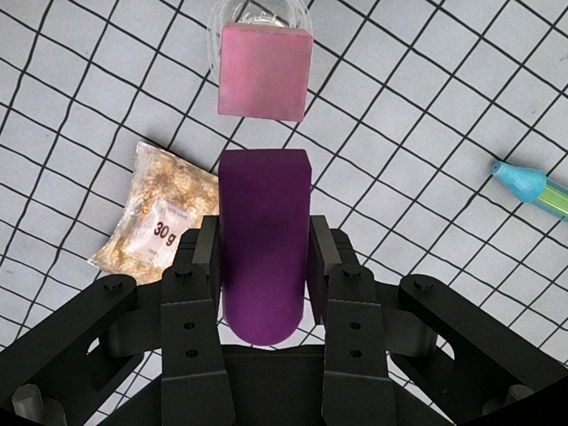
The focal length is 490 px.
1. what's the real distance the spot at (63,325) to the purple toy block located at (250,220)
6.0 cm
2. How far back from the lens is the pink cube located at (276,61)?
18.9 cm
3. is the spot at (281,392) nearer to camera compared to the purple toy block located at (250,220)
yes
